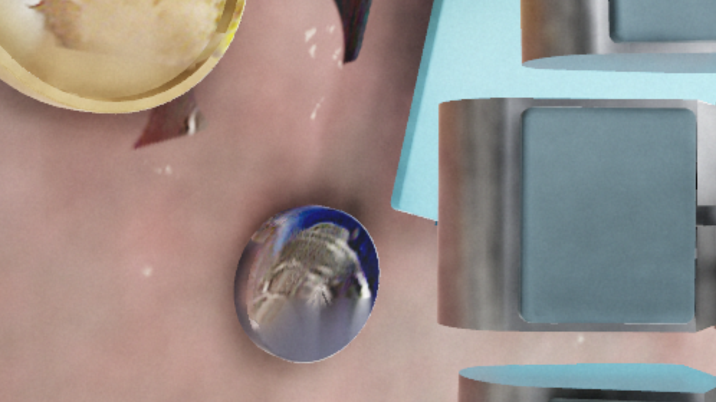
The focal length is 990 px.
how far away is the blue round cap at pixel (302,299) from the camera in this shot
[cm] ~20.2 centimetres
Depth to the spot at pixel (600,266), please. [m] ~0.099 metres
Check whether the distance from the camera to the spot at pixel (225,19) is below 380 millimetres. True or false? true
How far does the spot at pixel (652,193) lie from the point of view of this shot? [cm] ~9.9 centimetres
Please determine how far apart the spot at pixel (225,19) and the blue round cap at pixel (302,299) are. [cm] ~5.8 centimetres
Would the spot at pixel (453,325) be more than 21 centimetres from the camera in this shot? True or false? false
